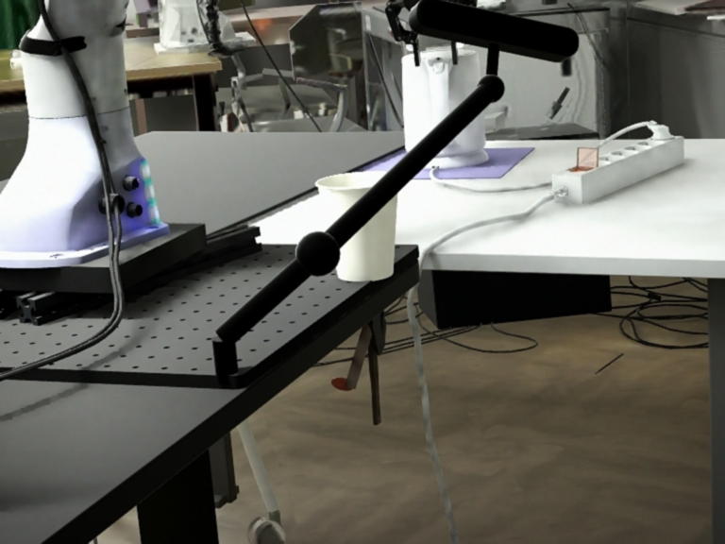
1. Could you estimate how far the white power strip at (600, 171) is from the camera? Report lengths in metres. Digits only.
2.04
2. Could you estimate how far the power strip cable at (430, 441) is from the camera? Report lengths in metres. Digits only.
1.81
3. Could you estimate how far the purple mat at (501, 156) is from the camera? Report lengths in metres. Digits only.
2.41
4. Could you estimate how far the surface at (83, 448) is from the camera? Report lengths in metres. Digits only.
1.20
5. Could you estimate how far the kettle power cord at (456, 184) is from the camera? Report lengths in metres. Digits only.
2.17
6. Could you estimate how far the surface at (158, 425) is from the camera? Report lengths in metres. Digits only.
1.23
